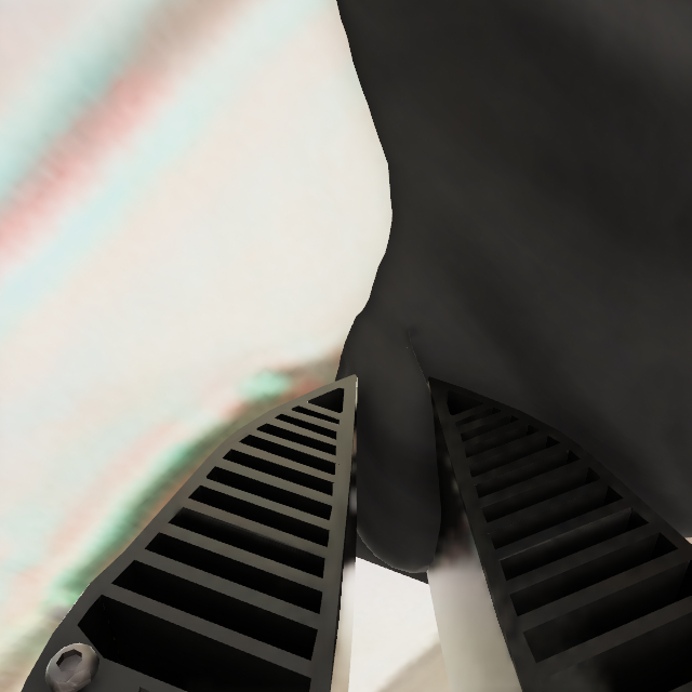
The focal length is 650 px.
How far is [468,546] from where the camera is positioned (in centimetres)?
6.3

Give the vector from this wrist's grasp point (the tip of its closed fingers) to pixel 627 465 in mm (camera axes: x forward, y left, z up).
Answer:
(2, -34, -1)

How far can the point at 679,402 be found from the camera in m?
0.084

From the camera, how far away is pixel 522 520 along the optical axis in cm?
6.3

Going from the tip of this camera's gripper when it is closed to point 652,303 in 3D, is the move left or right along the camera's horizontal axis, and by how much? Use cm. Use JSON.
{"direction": "right", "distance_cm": 2.7}

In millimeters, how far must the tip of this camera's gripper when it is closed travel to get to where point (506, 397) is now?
18

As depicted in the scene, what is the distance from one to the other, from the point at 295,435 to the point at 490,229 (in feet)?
0.107

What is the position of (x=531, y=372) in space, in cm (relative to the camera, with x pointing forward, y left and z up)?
(8.2, -2.4, -0.3)

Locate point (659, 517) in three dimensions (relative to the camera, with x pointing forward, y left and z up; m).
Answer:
(0.063, -0.031, -0.017)

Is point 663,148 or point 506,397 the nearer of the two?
point 663,148

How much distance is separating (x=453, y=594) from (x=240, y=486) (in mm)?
27

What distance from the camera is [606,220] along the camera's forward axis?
0.061 meters

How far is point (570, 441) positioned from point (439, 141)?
1.45 inches

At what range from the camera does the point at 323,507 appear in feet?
0.214

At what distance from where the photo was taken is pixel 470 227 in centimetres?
7.6

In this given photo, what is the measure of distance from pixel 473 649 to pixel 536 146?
4.9 cm

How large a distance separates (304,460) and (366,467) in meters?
0.014

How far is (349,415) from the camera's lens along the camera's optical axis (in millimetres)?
77

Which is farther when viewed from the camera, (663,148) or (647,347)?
(647,347)

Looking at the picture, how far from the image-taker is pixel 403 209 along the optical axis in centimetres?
8.4

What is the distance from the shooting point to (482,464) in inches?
2.79

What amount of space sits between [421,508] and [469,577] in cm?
1.5

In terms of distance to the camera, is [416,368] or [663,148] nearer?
[663,148]

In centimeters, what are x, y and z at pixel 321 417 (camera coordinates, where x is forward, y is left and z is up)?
(7.8, 0.3, -0.9)
